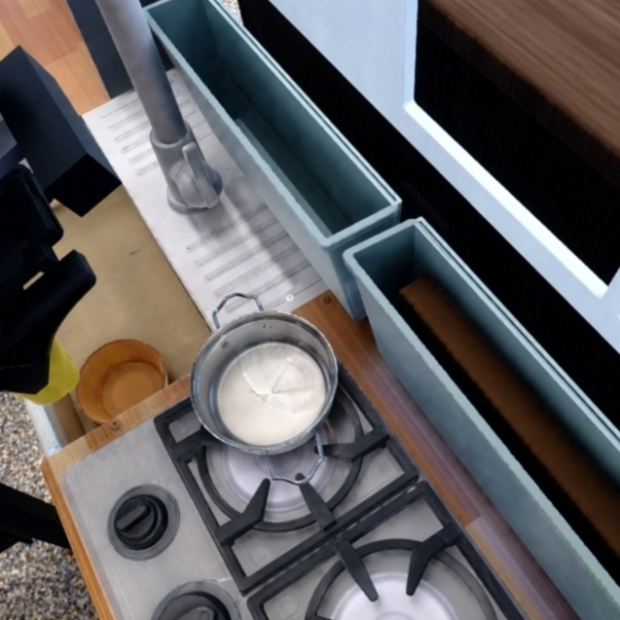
Q: Depth to the tap spout at pixel (127, 31), please. (in inches) Format: JSON
A: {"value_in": 16.1}
Q: Depth reading at the surface at (489, 132)? (in inches) Format: JSON
A: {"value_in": 19.0}
Q: I'd like to know which is nearer the camera: the tap lever at pixel (203, 192) or the stove knob at pixel (139, 531). Format: JSON
A: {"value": "stove knob"}
Q: Is the surface at (441, 447) at less than 40 inches from the camera? Format: JSON
A: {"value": true}
Q: What is the depth separation between the surface at (269, 71) and the surface at (439, 70), the farther of the two? (in inches) Format: JSON
A: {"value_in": 4.0}
Q: Does the surface at (81, 236) appear closer to the camera than the silver metal pot at pixel (233, 392) in this picture? Format: JSON
A: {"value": false}
